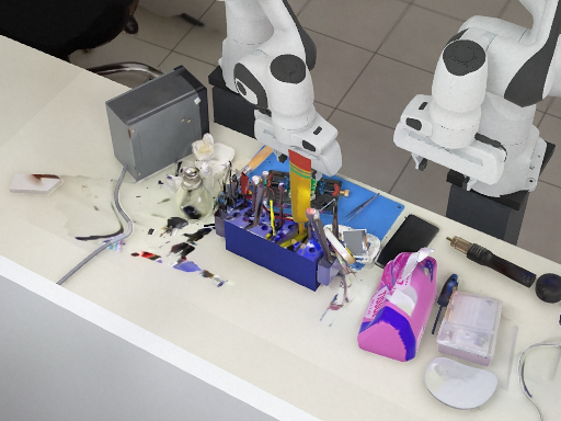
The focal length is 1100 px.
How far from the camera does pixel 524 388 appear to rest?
2051 mm

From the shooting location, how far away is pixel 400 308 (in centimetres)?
203.9

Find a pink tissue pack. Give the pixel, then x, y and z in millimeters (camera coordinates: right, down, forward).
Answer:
(390, 316), at (203, 195, 2028)

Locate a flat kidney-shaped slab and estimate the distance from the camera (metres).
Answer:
[460, 387], 2.016 metres

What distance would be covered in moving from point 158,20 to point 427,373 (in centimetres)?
228.4

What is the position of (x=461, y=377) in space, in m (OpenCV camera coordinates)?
(0.335, 0.309, 2.030)

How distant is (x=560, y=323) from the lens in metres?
2.145

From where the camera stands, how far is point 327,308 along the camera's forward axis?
2.174 metres

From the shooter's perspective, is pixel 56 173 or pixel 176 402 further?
pixel 56 173

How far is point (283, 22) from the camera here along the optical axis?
215.7cm

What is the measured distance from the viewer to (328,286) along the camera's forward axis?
7.249 feet

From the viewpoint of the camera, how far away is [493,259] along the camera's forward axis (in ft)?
7.256

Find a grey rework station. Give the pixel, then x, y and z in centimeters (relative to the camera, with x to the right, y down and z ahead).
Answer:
[167,132], at (-24.3, -16.8, 235.0)

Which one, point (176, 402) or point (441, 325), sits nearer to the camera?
point (176, 402)

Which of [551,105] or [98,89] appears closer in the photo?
[98,89]

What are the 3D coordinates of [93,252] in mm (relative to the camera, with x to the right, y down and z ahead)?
(-384, 87, 2257)

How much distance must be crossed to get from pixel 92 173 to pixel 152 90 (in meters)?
0.239

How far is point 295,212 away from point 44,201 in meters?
0.579

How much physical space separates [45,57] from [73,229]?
56.6 centimetres

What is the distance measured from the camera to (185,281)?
87.38 inches
